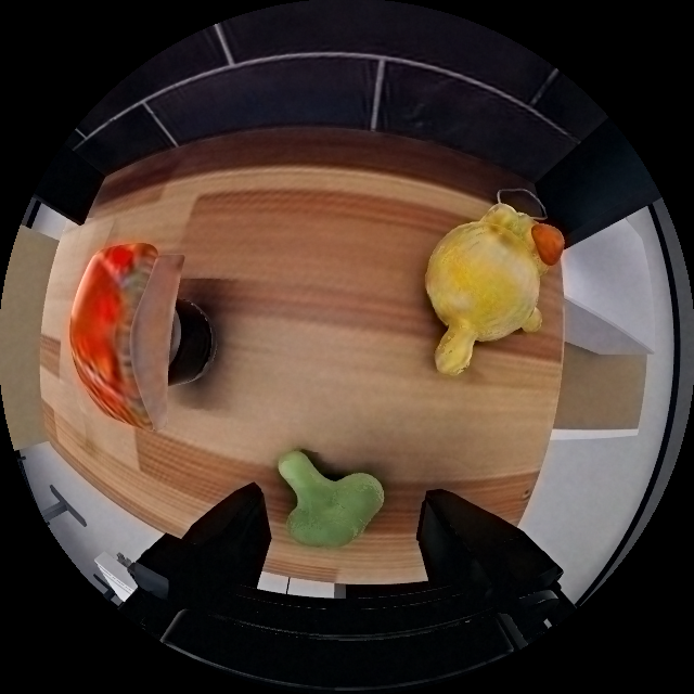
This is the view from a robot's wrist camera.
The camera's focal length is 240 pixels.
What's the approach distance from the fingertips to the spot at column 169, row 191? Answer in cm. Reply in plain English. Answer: Around 2.0 centimetres forward.
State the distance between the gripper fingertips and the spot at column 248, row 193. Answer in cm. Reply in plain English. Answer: It's 13.9 centimetres.
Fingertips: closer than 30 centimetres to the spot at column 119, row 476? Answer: yes
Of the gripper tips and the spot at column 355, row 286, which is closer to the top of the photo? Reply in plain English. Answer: The spot at column 355, row 286 is nearer the top of the photo than the gripper tips.
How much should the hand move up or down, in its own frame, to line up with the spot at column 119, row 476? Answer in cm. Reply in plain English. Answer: It's 2.3 centimetres down in the gripper's frame.
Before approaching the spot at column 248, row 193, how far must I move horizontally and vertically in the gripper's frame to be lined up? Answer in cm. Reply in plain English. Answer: Go 4.5 centimetres to the left and 13.0 centimetres up.
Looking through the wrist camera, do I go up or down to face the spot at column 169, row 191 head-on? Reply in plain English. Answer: Move the hand up.
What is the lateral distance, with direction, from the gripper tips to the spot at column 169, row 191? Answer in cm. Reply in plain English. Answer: Just about 10.0 centimetres to the left.
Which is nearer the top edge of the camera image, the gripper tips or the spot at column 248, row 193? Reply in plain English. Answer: The spot at column 248, row 193 is nearer the top of the camera image than the gripper tips.
